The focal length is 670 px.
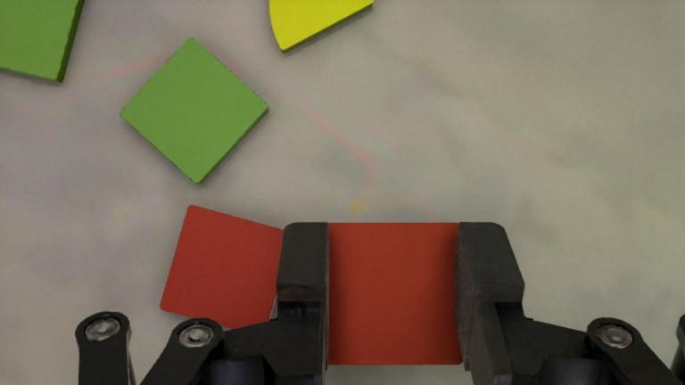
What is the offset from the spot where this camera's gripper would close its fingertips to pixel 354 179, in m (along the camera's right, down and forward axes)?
(-0.006, -0.017, 0.043)

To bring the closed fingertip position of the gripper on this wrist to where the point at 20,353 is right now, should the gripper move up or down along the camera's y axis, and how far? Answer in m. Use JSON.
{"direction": "down", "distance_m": 0.025}

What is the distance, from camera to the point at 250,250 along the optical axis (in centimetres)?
15.9

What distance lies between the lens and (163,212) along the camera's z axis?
163 mm

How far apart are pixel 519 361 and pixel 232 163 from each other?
9.3 centimetres

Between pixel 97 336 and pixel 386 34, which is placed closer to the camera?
pixel 97 336

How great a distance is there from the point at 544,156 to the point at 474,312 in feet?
0.238

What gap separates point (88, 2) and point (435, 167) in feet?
0.311

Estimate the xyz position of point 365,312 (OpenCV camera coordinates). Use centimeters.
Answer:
(0.4, 2.2, 12.2)

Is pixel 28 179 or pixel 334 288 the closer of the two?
pixel 334 288

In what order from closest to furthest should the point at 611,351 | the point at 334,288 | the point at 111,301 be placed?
1. the point at 611,351
2. the point at 334,288
3. the point at 111,301

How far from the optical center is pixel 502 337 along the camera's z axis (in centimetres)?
9.8

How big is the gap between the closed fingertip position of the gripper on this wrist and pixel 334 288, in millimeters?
11

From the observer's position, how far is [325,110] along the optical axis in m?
0.165

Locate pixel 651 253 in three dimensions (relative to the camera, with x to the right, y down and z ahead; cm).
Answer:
(7.5, 1.5, 16.4)

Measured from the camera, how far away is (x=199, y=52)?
16.2cm

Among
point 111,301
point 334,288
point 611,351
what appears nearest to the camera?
point 611,351

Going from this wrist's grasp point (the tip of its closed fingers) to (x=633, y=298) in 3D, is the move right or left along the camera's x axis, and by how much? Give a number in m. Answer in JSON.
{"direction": "right", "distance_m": 0.062}

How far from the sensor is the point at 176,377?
0.087 m

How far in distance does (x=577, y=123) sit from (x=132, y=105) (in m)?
0.108

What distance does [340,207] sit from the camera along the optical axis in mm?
164

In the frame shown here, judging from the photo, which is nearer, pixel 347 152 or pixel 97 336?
pixel 97 336

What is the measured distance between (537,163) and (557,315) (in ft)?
0.122

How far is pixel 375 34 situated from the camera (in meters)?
0.166

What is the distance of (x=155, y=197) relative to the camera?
163 mm

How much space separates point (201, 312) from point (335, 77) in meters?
0.065

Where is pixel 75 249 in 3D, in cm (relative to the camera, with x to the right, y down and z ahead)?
(-6.5, 1.4, 16.2)
